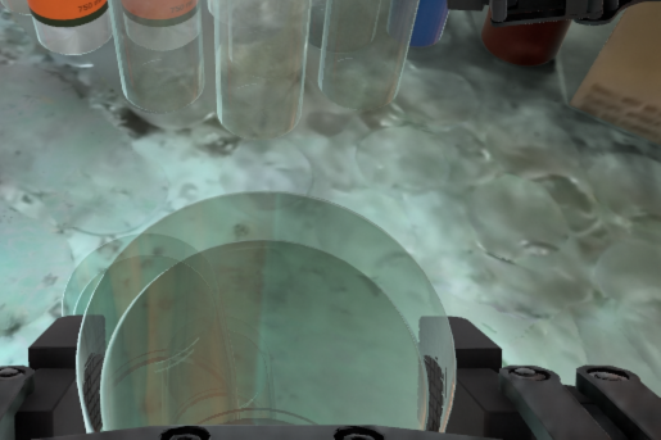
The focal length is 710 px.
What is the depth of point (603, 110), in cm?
59.3
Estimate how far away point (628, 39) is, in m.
0.537
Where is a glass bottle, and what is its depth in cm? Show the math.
Pixel: (166, 21)
Edge pixels: (110, 20), (201, 16)
Size in pixels = sqrt((201 - 110)**2 + (20 - 16)**2) = 91 px
True size ~ 6.9 cm
Depth = focal length * true size / size in pixels = 710 * 6.9 / 91 = 53.8 cm
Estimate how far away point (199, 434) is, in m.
0.068
